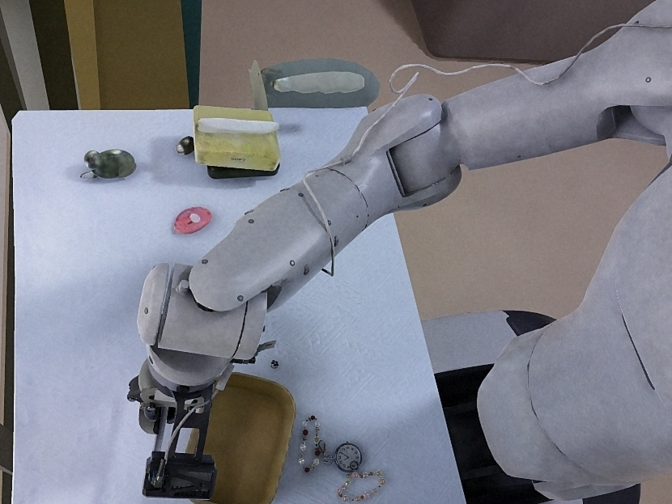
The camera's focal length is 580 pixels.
From the camera, the dark green ornament at x=125, y=161 is more distant than the spot at x=230, y=483 by thirteen centimetres.
The camera is separated from the yellow tissue box at x=231, y=126 by eighty-eight centimetres.
Looking through the camera, the spot at x=156, y=383 is about fifty-nine centimetres away.
Comparing the spot at x=455, y=396 with the silver pocket watch at x=346, y=455, the nearer to the camera is the silver pocket watch at x=346, y=455.
Of the spot at x=332, y=212 and the pink oval disc at x=194, y=218, nearest the camera position is the spot at x=332, y=212.
